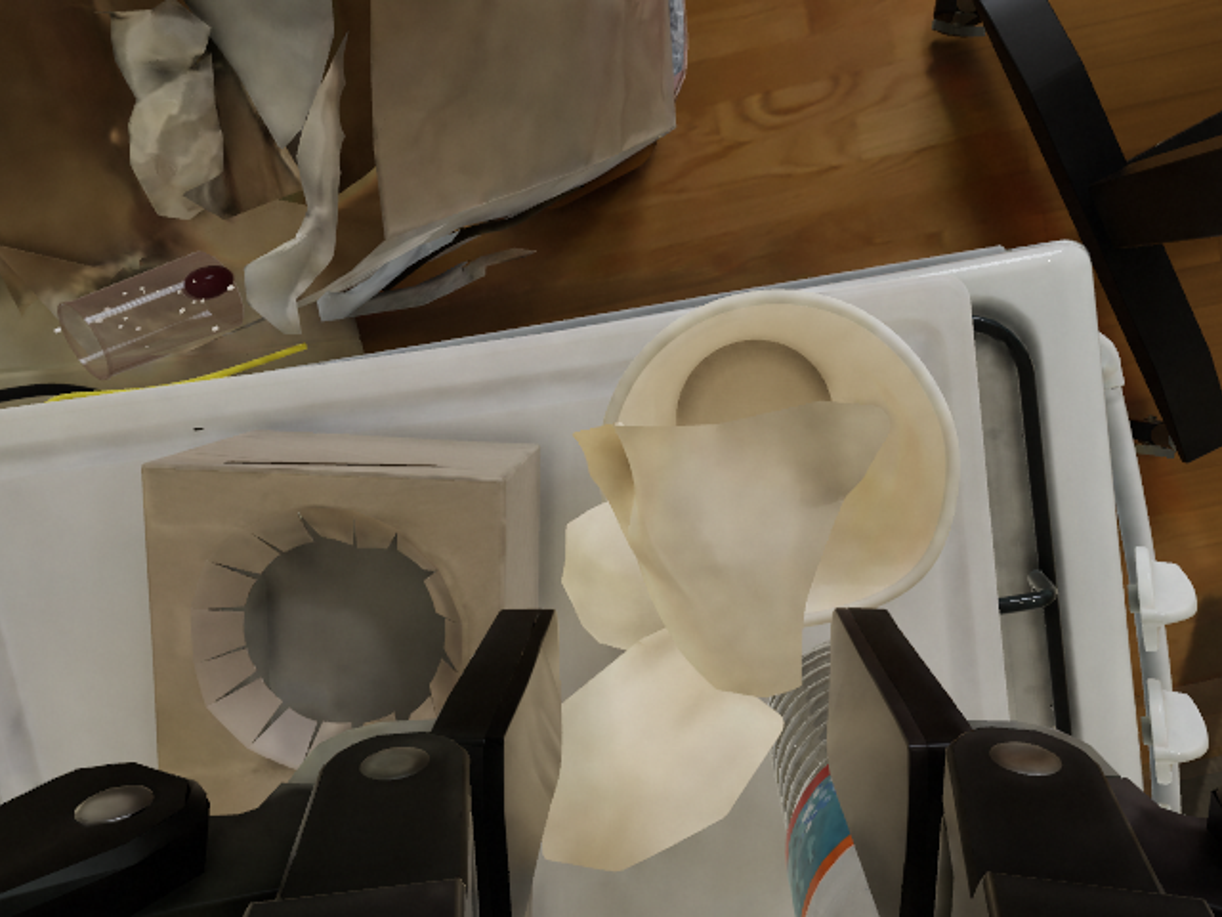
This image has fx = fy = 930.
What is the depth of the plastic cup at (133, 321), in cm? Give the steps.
Real size ~ 9.7 cm
Endpoints: (70, 346), (234, 284)
Apparent size = sqrt((234 - 70)**2 + (346 - 284)**2) = 175 px
Distance = focal length * real size / apparent size = 930 * 9.7 / 175 = 51.5 cm
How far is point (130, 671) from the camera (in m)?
0.37
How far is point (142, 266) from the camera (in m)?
0.58
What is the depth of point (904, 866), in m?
0.08
